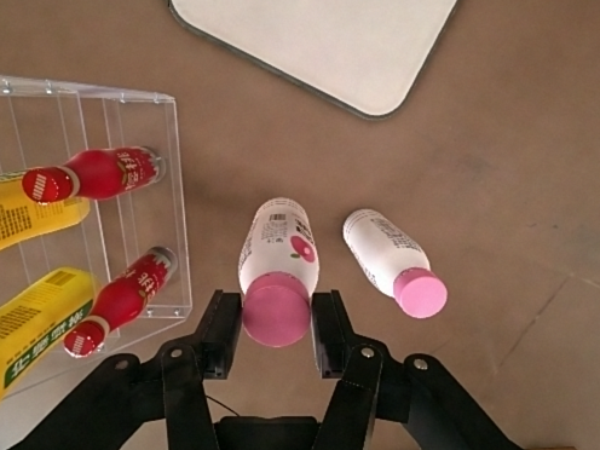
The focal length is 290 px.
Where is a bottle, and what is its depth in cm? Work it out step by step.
Location: (287, 243)
Edges: (244, 244), (315, 247)
Apparent size = √((315 − 244)² + (247 − 244)²) = 71 px
True size ≈ 5.2 cm
Depth = focal length × true size ÷ apparent size = 290 × 5.2 ÷ 71 = 21.2 cm
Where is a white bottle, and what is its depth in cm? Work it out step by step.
Location: (382, 244)
Edges: (360, 264), (403, 232)
Apparent size = √((403 − 360)² + (264 − 232)²) = 54 px
True size ≈ 5.6 cm
Depth = focal length × true size ÷ apparent size = 290 × 5.6 ÷ 54 = 30.1 cm
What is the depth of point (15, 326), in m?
0.26
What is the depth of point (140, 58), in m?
0.37
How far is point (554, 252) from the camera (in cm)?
44.3
